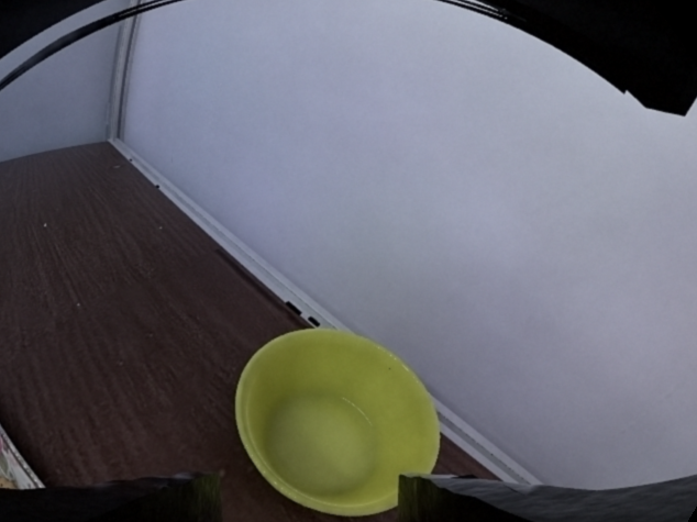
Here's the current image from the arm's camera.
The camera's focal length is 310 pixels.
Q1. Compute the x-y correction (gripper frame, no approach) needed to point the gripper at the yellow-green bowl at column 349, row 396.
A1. 2.8 cm right, 1.3 cm down

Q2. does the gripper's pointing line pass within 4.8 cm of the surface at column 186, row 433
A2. No

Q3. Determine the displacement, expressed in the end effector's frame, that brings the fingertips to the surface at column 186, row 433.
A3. 7.5 cm left, 2.8 cm down, 10.0 cm forward

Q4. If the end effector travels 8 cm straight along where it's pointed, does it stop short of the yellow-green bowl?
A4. Yes

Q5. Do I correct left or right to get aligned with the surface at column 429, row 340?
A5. Right

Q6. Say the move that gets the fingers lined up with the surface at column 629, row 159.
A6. 20.2 cm right, 13.7 cm up

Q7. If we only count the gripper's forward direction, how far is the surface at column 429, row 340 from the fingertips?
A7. 18.5 cm

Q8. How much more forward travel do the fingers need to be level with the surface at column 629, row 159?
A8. 3.0 cm

